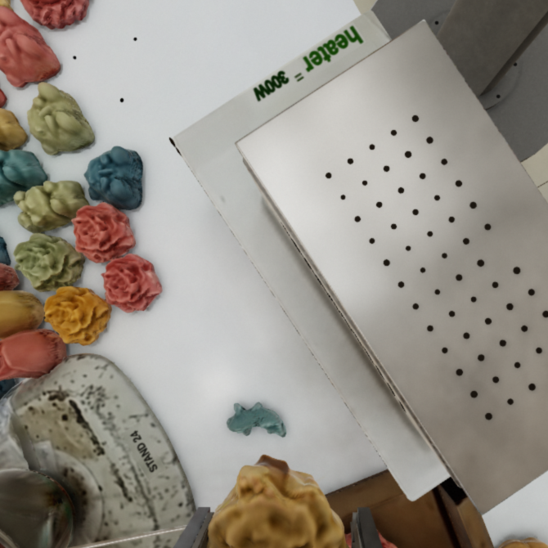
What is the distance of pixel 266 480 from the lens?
9.4 cm

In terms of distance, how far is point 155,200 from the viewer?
28.4cm

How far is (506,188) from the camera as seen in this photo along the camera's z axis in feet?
0.338

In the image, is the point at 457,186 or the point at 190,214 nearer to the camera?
the point at 457,186

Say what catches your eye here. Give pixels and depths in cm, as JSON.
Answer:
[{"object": "heating machine", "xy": [320, 182], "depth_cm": 11.4}, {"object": "red flower bud", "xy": [0, 359], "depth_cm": 25.1}]

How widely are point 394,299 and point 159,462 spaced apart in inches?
10.01

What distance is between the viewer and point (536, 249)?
10.0 cm

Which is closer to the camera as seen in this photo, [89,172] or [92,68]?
[89,172]

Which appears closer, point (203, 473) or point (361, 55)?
point (361, 55)

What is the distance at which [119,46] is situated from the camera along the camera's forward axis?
29.6 centimetres

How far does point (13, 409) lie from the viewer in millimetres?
266

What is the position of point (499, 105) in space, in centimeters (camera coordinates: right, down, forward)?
(54.4, -39.9, 64.4)

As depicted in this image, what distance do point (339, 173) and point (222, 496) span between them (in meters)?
0.288

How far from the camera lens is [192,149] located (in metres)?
0.190

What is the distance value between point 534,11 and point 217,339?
0.707m

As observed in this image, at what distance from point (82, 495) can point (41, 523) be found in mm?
38

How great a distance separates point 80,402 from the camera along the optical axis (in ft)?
0.850

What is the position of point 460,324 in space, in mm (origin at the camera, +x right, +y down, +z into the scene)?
(73, 20, 103)
